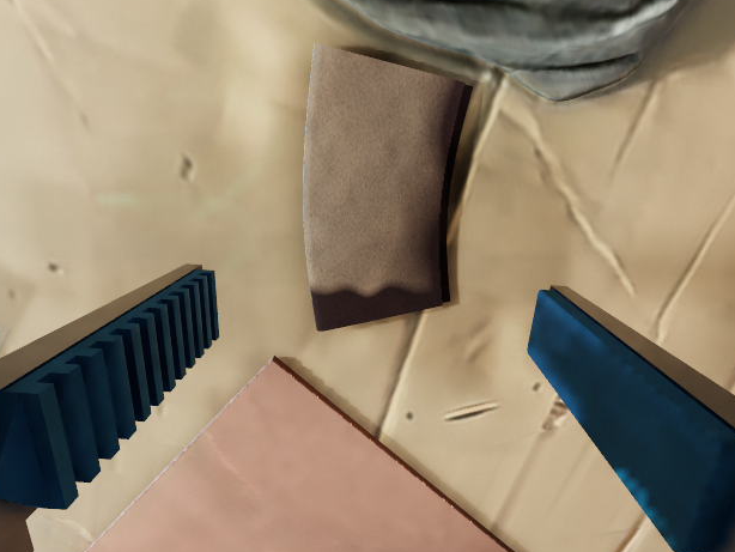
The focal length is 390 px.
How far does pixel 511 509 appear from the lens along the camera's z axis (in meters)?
0.17

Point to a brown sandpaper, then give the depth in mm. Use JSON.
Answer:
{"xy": [389, 119], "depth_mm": 116}

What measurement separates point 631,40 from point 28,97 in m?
0.18

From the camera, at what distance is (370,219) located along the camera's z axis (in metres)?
0.12

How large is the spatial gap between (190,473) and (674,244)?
0.20 metres

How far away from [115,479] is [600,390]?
0.19m

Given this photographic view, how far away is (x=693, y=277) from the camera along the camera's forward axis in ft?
0.43

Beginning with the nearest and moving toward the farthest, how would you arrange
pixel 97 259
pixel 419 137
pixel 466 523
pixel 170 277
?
pixel 170 277
pixel 419 137
pixel 97 259
pixel 466 523

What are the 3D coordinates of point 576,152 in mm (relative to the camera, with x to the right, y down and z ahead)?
(65, -38, 121)

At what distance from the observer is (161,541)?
17.4 centimetres

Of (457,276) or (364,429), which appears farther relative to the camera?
(364,429)

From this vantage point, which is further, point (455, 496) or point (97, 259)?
point (455, 496)

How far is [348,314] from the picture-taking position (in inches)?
5.29

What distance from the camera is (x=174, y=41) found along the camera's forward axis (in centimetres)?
11.6

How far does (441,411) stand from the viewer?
0.499 ft

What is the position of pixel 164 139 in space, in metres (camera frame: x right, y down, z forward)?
(-0.064, -0.043, 0.125)

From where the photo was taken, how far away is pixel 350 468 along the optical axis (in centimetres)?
15.7

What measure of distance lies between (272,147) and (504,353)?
0.11 metres
